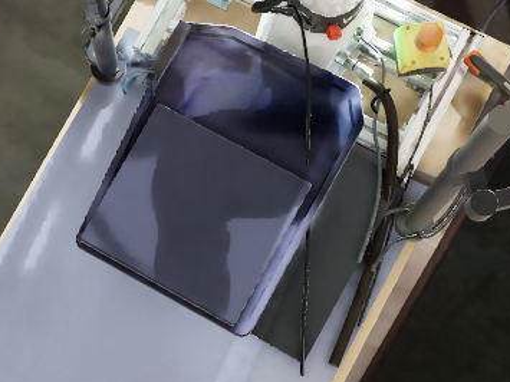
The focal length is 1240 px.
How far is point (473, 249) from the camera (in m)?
2.727
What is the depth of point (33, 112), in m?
2.902
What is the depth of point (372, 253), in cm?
197.7
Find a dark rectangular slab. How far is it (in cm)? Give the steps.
Location: (165, 230)
Endpoints: (119, 170), (272, 255)
Size in pixels = √((272 − 119)² + (255 − 170)²) = 175 px
Real size ≈ 25.9 cm
Depth = focal length × real size / size in pixels = 1240 × 25.9 / 175 = 183.5 cm
